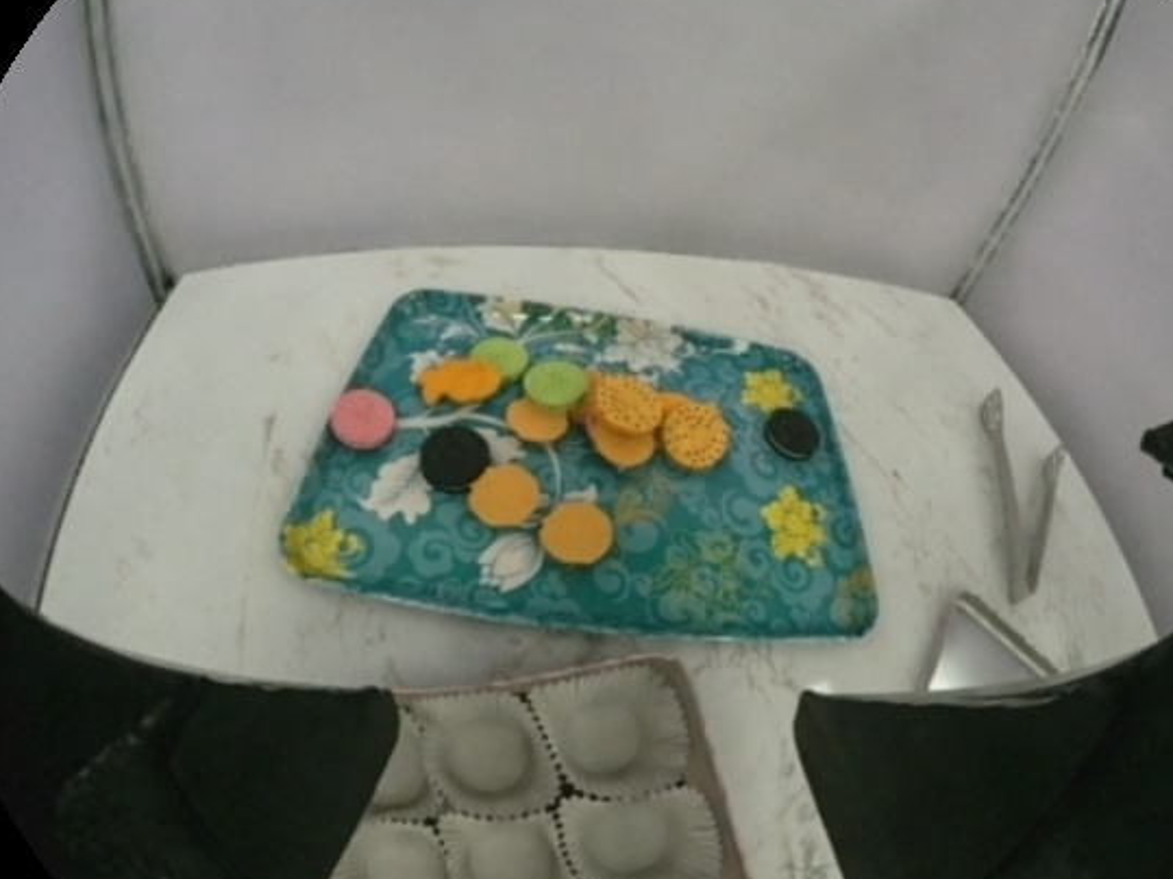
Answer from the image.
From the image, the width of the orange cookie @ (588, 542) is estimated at 0.042 meters.
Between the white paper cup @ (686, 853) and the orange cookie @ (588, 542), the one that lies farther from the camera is the orange cookie.
